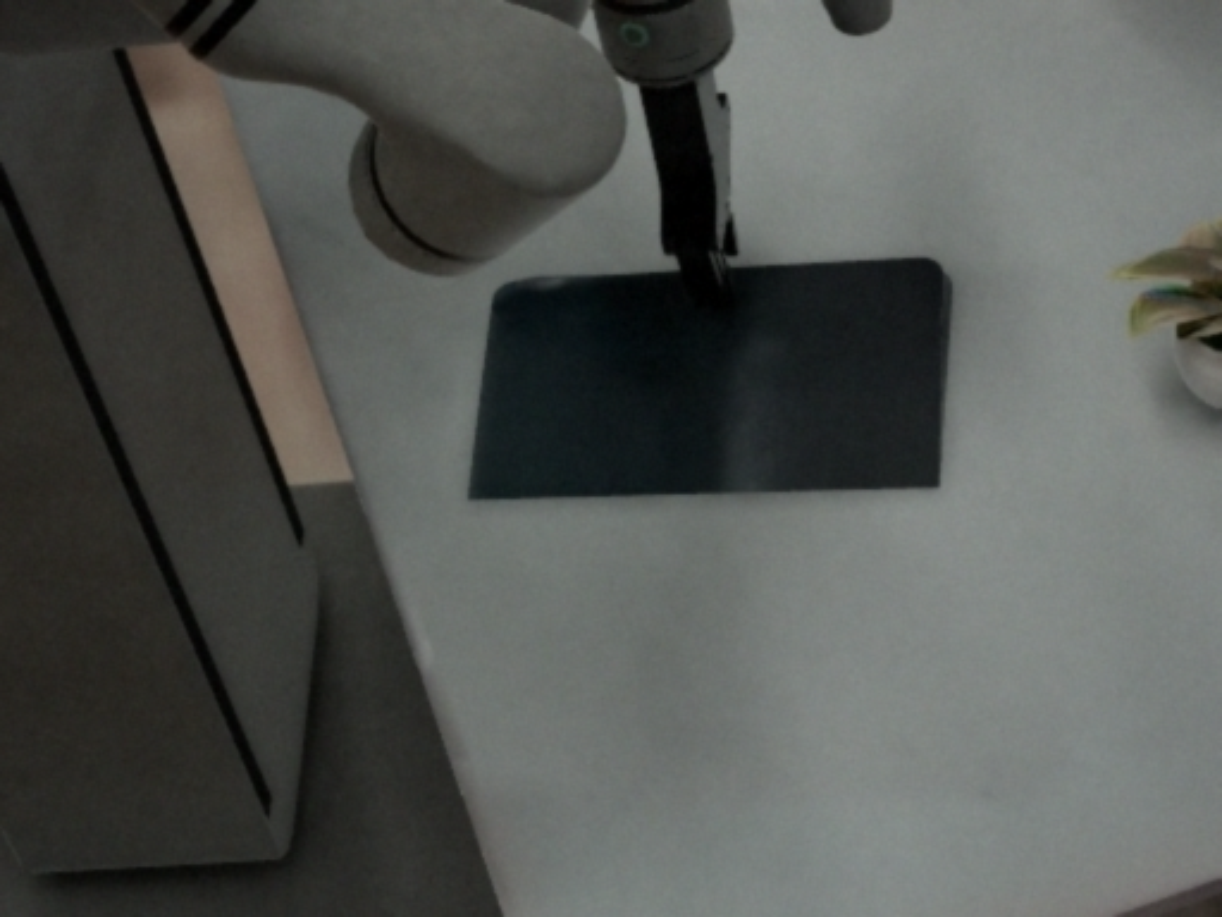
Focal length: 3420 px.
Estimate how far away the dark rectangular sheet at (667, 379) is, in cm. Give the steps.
Actual size ≈ 21.2 cm
Edges: (482, 384), (947, 372)
Size in pixels = √((947 − 482)² + (384 − 372)²) = 465 px
Distance = focal length × actual size ÷ size in pixels = 3420 × 21.2 ÷ 465 = 155.9 cm
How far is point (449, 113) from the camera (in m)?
1.156
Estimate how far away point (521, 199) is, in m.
1.166
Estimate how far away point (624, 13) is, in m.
1.399
